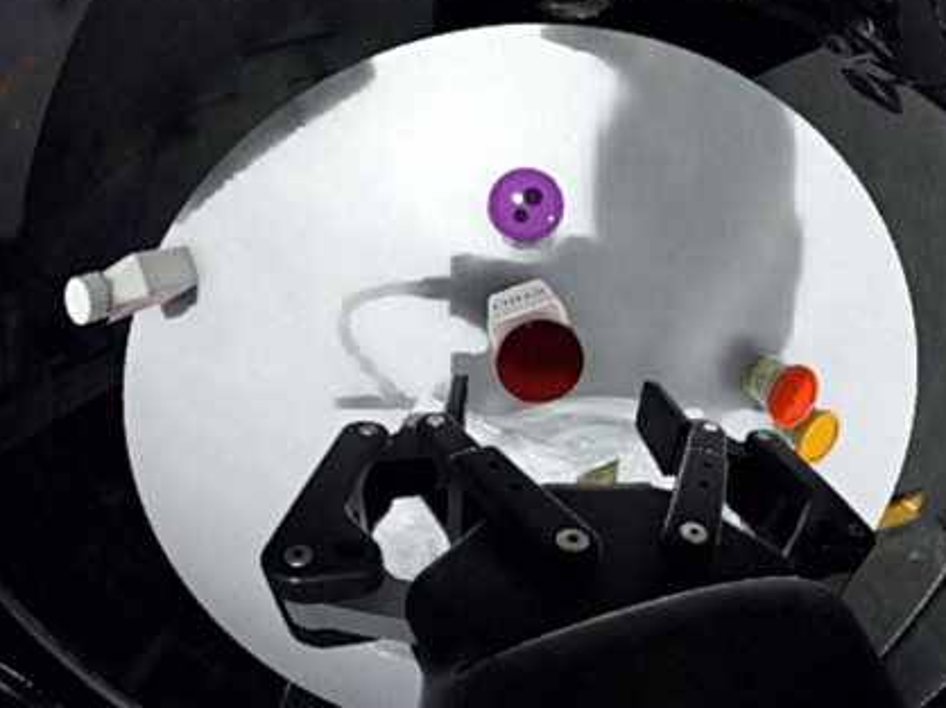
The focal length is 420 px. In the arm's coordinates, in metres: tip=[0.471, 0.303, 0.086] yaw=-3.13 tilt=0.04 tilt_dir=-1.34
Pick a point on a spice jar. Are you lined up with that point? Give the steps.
Spice jar: pixel (546, 304)
Going straight down, the gripper lands at: (545, 367)
Error right in the picture ≈ 0.001 m
Error up in the picture ≈ 0.026 m
Picture right, in the arm's axes = (cos(yaw), sin(yaw)) = (cos(-3.13), sin(-3.13)) = (-1.000, -0.012)
Picture up, in the arm's axes = (-sin(yaw), cos(yaw)) = (0.012, -1.000)
Move = error right × picture right + error up × picture up = 0.001 × (-1.000, -0.012) + 0.026 × (0.012, -1.000) = (-0.001, -0.026) m
Goal = tip + move = (0.471, 0.303) + (-0.001, -0.026) = (0.470, 0.277) m
Length of the move = √((-0.001)² + (-0.026)²) = 0.026 m
Lined up (within 0.02 m)? 0.026 ≥ 0.02, so no
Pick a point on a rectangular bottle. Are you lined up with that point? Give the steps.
Rectangular bottle: pixel (173, 274)
Going straight down, the gripper lands at: (545, 367)
Error right in the picture ≈ -0.274 m
Error up in the picture ≈ 0.030 m
Picture right, in the arm's axes = (cos(yaw), sin(yaw)) = (cos(-3.13), sin(-3.13)) = (-1.000, -0.012)
Picture up, in the arm's axes = (-sin(yaw), cos(yaw)) = (0.012, -1.000)
Move = error right × picture right + error up × picture up = -0.274 × (-1.000, -0.012) + 0.030 × (0.012, -1.000) = (0.274, -0.027) m
Goal = tip + move = (0.471, 0.303) + (0.274, -0.027) = (0.745, 0.276) m
Length of the move = √(0.274² + (-0.027)²) = 0.275 m
Lined up (within 0.02 m)? 0.275 ≥ 0.02, so no
